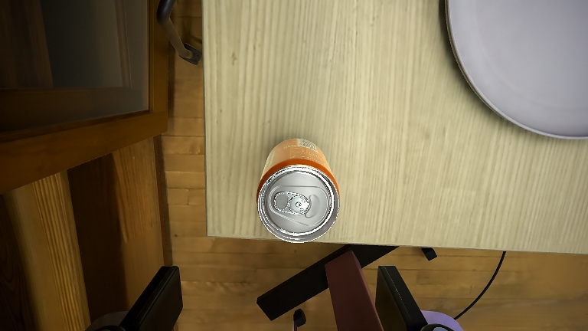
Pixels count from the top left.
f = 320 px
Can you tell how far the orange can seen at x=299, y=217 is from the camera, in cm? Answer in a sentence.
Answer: The depth is 21.4 centimeters.
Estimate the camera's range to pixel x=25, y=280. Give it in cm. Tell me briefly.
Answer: Roughly 61.3 centimeters from the viewpoint.
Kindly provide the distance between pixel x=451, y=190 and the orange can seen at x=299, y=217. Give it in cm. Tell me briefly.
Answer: Roughly 18.5 centimeters in a straight line.
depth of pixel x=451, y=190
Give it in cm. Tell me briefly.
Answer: Around 31.9 centimeters.
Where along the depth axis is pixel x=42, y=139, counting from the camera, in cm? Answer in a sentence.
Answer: I'd estimate 41.9 centimeters.
